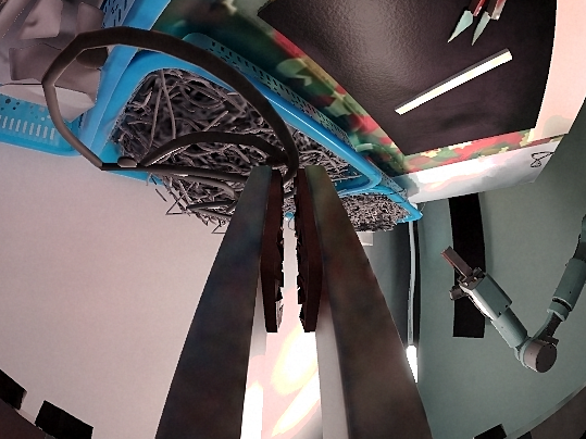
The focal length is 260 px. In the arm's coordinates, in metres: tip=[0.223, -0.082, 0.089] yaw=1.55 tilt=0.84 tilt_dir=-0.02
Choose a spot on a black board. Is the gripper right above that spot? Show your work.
Black board: at (397, 30)
Going straight down, the gripper lands at: (288, 182)
Offset right in the image: about 0.082 m
Offset up in the image: about -0.039 m (as if seen from straight overhead; perspective puts the point's pixel above the landing spot)
Image right, in the arm's axes = (cos(yaw), sin(yaw)) = (cos(1.55), sin(1.55)) = (0.021, 1.000)
Image up, in the arm's axes = (-sin(yaw), cos(yaw)) = (-1.000, 0.021)
Move = offset right * image right + offset up * image up = 0.082 * (0.021, 1.000) + (-0.039) * (-1.000, 0.021) = (0.041, 0.081) m
Target = tip + move = (0.223, -0.082) + (0.041, 0.081) = (0.264, -0.001) m
Distance to move = sqrt(0.041^2 + 0.081^2) = 0.091 m
Lined up (within 0.02 m)? 0.091 >= 0.02, so no
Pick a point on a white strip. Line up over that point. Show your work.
White strip: at (413, 101)
Going straight down, the gripper lands at: (288, 182)
Offset right in the image: about 0.126 m
Offset up in the image: about -0.118 m (as if seen from straight overhead; perspective puts the point's pixel above the landing spot)
Image right, in the arm's axes = (cos(yaw), sin(yaw)) = (cos(1.55), sin(1.55)) = (0.021, 1.000)
Image up, in the arm's axes = (-sin(yaw), cos(yaw)) = (-1.000, 0.021)
Move = offset right * image right + offset up * image up = 0.126 * (0.021, 1.000) + (-0.118) * (-1.000, 0.021) = (0.121, 0.124) m
Target = tip + move = (0.223, -0.082) + (0.121, 0.124) = (0.344, 0.042) m
Distance to move = sqrt(0.121^2 + 0.124^2) = 0.173 m
Lined up already (within 0.02 m)? 0.173 >= 0.02, so no
